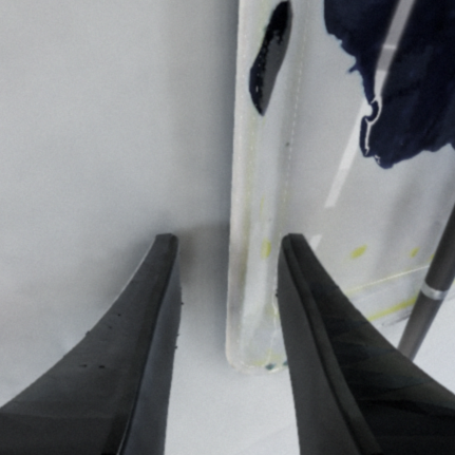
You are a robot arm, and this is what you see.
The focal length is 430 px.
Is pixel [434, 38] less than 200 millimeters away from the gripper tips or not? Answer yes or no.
Yes.
